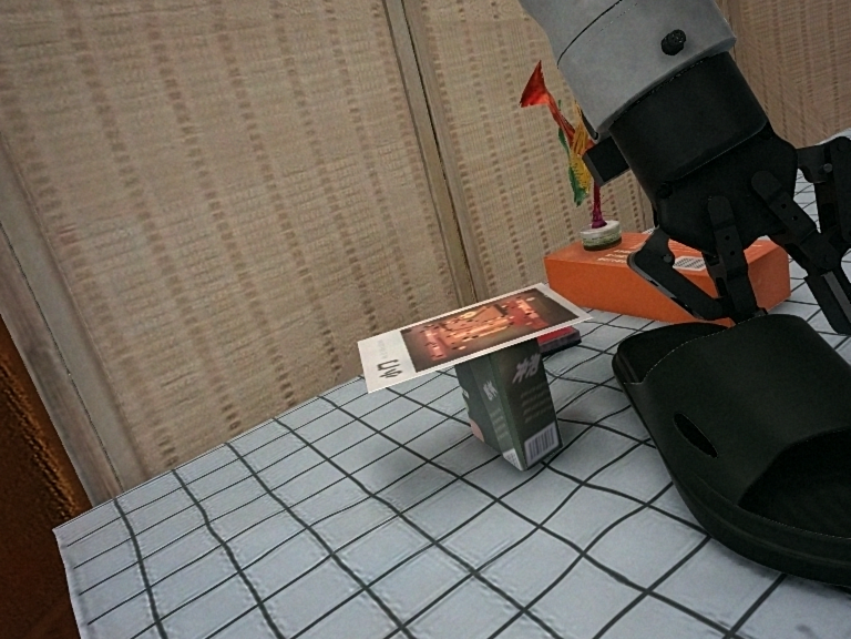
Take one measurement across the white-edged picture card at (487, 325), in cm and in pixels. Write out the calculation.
Real size ≈ 13.8 cm
Endpoints: (363, 367), (566, 299)
Size in the image = √((566 - 363)² + (367 - 299)²) = 214 px
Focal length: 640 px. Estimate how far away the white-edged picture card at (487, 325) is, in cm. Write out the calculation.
Depth = focal length × real size / size in the image = 640 × 13.8 / 214 = 41.3 cm
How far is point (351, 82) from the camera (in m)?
0.704
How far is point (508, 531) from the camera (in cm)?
35.5
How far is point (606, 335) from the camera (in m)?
0.563
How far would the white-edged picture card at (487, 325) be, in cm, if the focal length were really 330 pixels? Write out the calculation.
Depth = focal length × real size / size in the image = 330 × 13.8 / 214 = 21.3 cm
